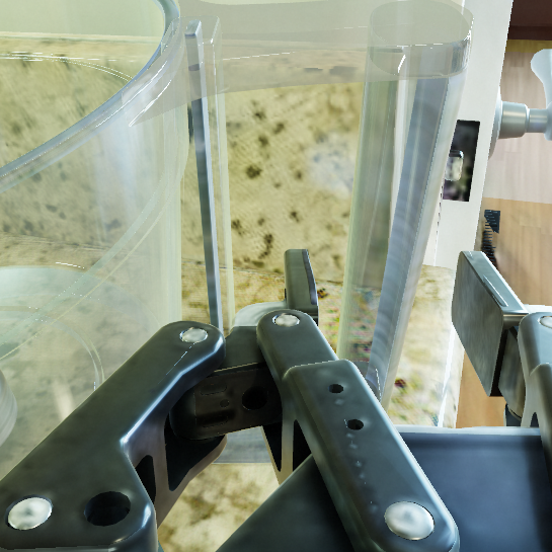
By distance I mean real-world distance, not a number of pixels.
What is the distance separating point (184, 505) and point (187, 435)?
0.301 ft

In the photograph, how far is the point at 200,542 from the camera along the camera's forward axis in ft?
0.641

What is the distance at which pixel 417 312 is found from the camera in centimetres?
26.9

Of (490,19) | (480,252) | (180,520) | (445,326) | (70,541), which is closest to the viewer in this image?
(70,541)

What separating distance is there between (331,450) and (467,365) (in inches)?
56.39

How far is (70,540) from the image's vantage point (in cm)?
7.7

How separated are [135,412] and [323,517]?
0.034 m

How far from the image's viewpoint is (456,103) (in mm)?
131

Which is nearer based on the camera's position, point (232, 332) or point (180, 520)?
point (232, 332)

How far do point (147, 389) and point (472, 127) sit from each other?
319 millimetres

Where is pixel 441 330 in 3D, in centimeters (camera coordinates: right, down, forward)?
(6.8, 2.3, 26.0)

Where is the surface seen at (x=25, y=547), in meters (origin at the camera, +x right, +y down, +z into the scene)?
(-0.030, 0.033, 0.076)

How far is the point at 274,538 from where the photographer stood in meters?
0.081

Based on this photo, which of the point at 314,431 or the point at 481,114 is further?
the point at 481,114

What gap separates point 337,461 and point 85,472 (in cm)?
3.5

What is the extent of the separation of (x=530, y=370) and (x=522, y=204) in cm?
196.4

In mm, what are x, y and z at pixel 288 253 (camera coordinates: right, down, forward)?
(3, -6, 163)

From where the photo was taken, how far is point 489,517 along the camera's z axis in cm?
8.4

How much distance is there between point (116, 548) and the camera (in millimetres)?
77

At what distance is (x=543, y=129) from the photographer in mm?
418

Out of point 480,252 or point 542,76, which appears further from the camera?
point 542,76

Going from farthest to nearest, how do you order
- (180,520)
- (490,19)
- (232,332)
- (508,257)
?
(508,257)
(490,19)
(180,520)
(232,332)

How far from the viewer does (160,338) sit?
119mm
